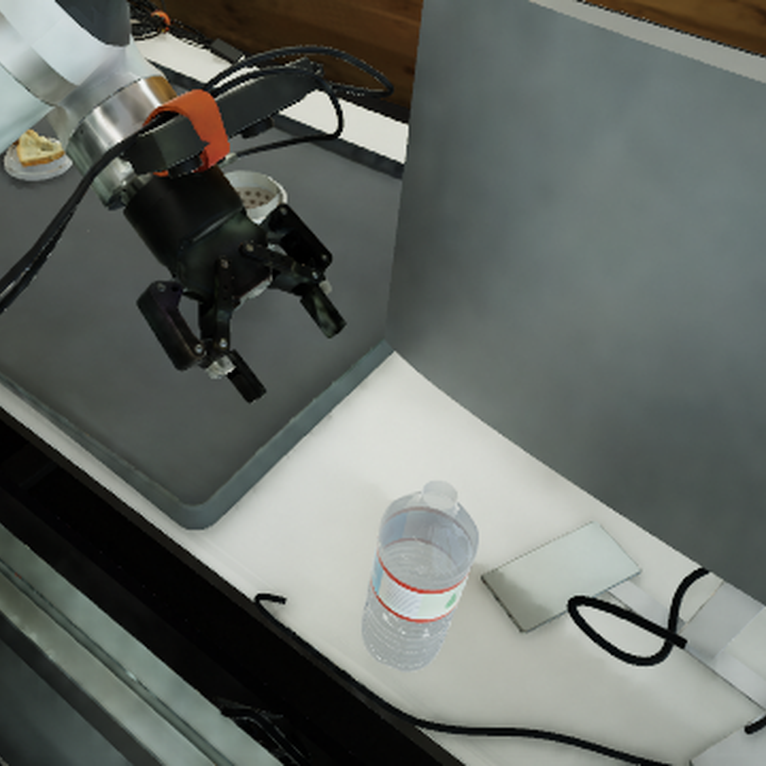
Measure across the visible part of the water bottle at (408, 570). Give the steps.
Physical span ≈ 6.2 cm
Endpoints: (372, 557), (461, 590)
Apparent span = √((461 - 372)² + (590 - 557)²) = 95 px
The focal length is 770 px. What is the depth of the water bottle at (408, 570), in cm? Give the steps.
Depth = focal length × physical span / apparent span = 770 × 6.2 / 95 = 50.3 cm
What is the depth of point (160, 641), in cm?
91.7
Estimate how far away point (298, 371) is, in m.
0.821
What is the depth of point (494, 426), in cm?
63.5
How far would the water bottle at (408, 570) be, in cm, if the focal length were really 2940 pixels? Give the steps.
Depth = focal length × physical span / apparent span = 2940 × 6.2 / 95 = 191.9 cm
